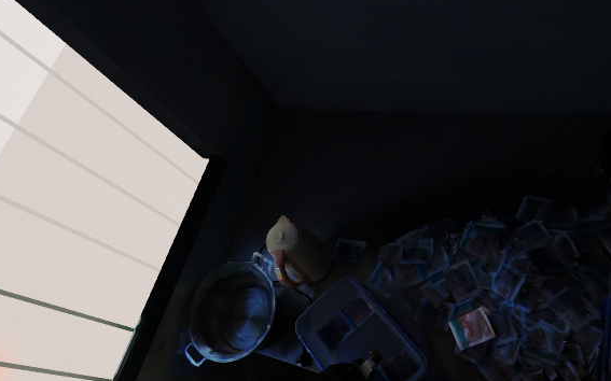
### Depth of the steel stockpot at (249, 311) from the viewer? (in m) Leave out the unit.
1.65

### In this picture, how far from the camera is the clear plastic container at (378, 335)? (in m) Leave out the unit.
1.42

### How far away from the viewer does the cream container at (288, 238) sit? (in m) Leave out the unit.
1.43

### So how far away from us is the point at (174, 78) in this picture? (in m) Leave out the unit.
1.51

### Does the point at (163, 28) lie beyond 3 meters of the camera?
No

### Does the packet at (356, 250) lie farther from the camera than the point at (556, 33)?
Yes

